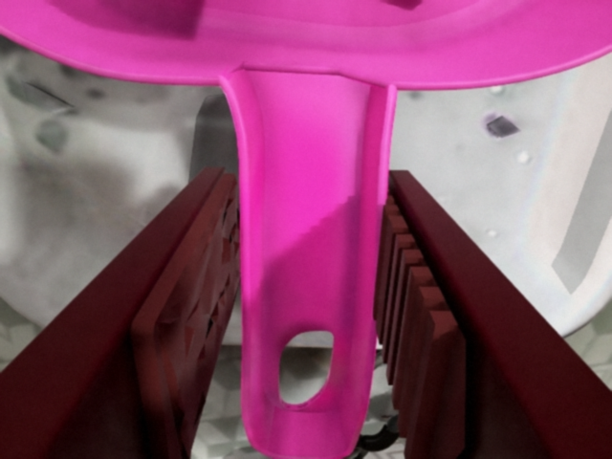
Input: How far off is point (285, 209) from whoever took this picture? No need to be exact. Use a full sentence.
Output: The distance between the camera and point (285, 209) comes out to 7 centimeters.
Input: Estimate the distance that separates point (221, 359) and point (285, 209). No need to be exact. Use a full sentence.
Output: Measured in 3D, the distance from point (221, 359) to point (285, 209) is 12 centimeters.
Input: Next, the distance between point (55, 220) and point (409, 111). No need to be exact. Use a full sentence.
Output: Point (55, 220) and point (409, 111) sit about 12 centimeters from each other.
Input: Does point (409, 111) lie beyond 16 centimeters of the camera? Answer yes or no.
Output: no
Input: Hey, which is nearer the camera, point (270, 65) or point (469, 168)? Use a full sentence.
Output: Between point (270, 65) and point (469, 168), the one closer to the camera is point (270, 65).
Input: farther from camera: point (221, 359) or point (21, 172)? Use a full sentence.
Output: Checking point (221, 359) against point (21, 172), the farther from the camera turns out to be point (221, 359).
